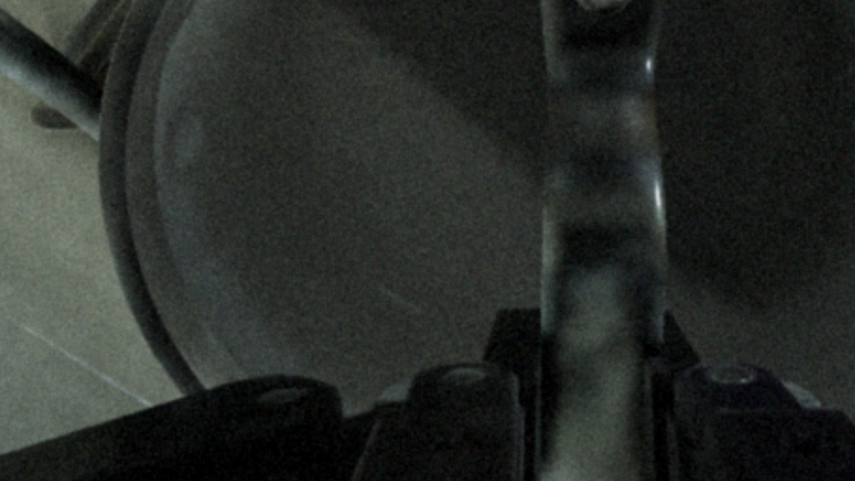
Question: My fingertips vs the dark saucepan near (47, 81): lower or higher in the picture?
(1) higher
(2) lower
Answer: (2) lower

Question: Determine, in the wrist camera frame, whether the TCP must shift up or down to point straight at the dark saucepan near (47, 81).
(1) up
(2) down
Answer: (1) up

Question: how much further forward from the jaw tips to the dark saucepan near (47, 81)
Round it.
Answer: 0.02 meters

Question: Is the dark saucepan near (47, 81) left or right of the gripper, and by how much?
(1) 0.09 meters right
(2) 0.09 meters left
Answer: (2) 0.09 meters left

